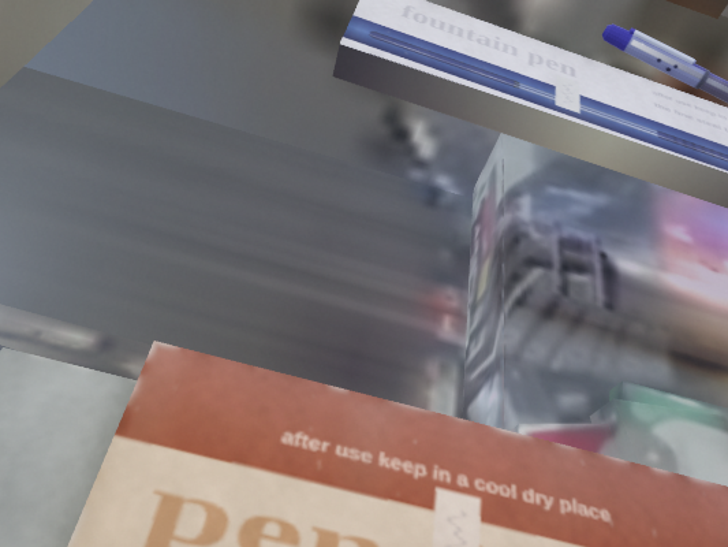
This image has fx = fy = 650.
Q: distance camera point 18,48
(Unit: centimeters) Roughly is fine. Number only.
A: 20
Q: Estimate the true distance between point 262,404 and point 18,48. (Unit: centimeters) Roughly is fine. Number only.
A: 14
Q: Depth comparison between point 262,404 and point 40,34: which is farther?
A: point 40,34
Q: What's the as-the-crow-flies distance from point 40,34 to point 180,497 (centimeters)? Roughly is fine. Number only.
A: 16
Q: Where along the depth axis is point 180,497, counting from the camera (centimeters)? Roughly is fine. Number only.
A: 12
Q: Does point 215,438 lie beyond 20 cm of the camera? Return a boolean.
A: false
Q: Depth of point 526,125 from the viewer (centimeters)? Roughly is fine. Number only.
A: 24
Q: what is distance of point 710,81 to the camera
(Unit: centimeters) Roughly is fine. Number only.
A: 29
